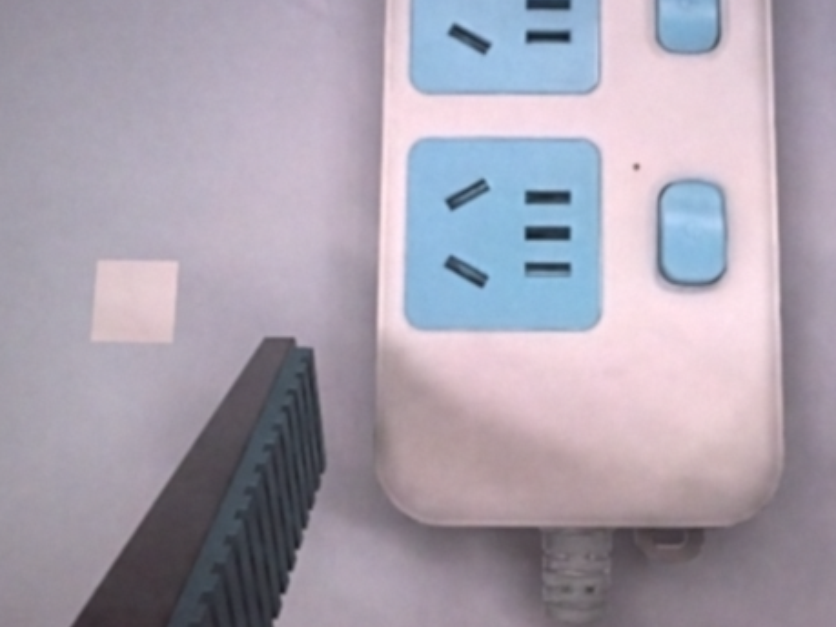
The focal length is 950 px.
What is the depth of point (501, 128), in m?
0.168
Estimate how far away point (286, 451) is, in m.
0.128
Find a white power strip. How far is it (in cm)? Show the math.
Pixel: (603, 161)
Endpoints: (378, 246), (779, 246)
Apparent span = 779 - 378 = 401 px
Actual span ~ 7.0 cm
Distance from the camera = focal length * actual span / apparent span = 950 * 7.0 / 401 = 16.6 cm
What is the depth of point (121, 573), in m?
0.100
